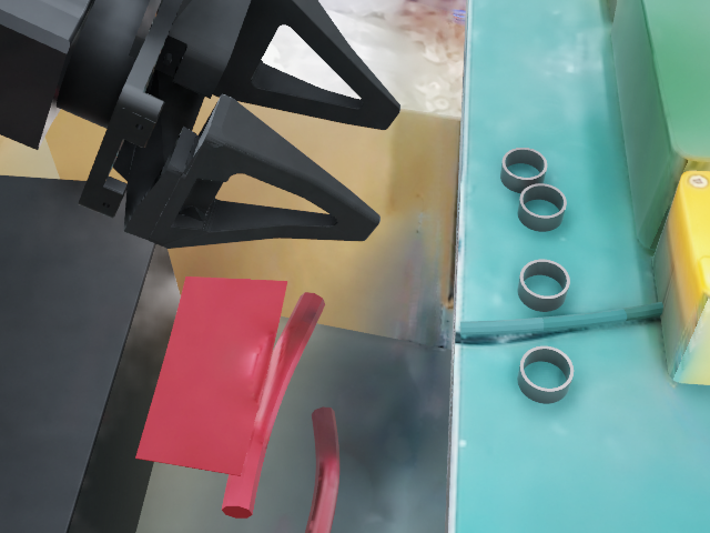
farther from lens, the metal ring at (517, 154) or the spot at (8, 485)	spot at (8, 485)
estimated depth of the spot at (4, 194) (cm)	113.7
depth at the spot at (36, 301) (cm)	103.9
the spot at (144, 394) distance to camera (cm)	108.8
